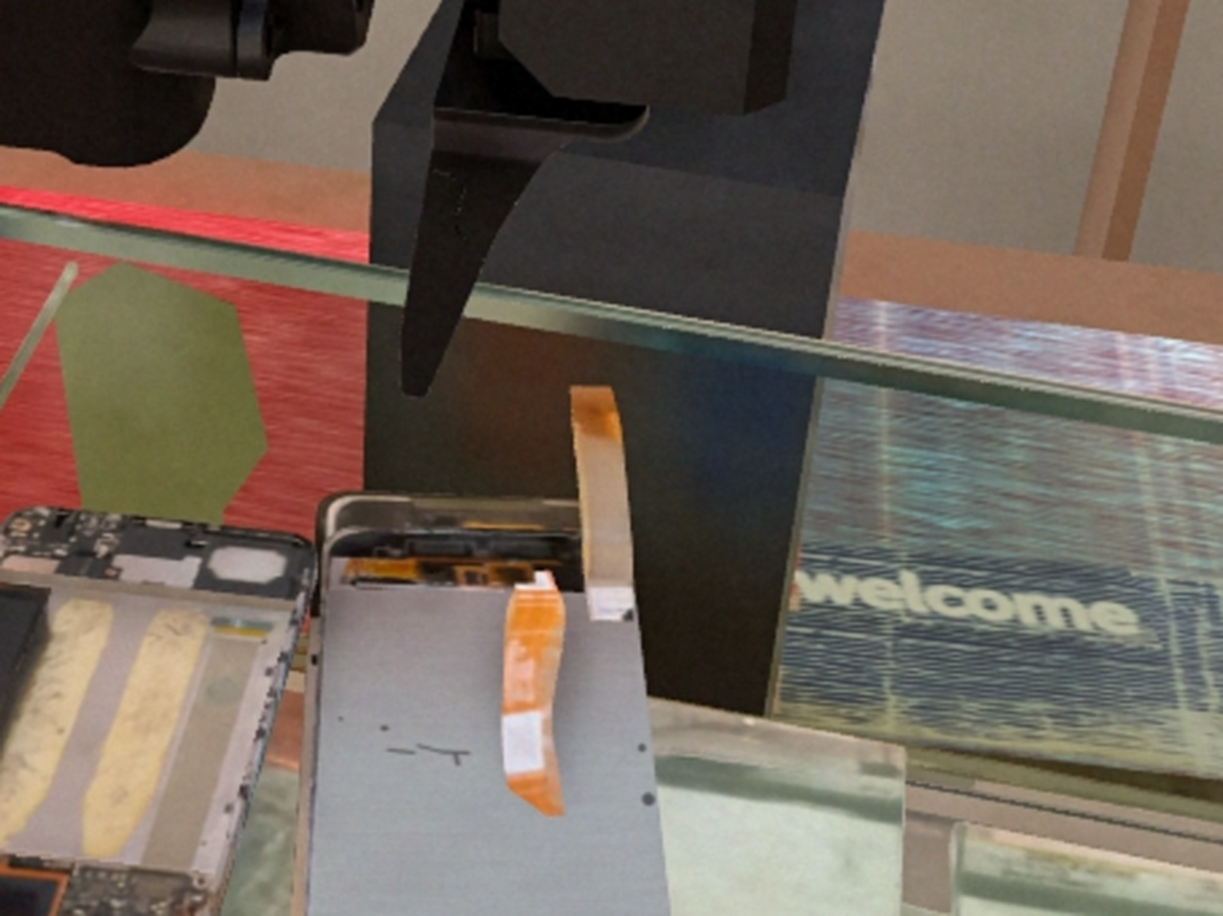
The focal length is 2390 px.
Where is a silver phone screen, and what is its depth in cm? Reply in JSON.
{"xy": [456, 836], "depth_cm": 45.8}
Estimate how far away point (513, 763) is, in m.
0.474
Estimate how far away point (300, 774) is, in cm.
47.2
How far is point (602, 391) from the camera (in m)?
0.581
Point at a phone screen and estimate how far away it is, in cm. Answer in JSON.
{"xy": [405, 507], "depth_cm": 54.5}
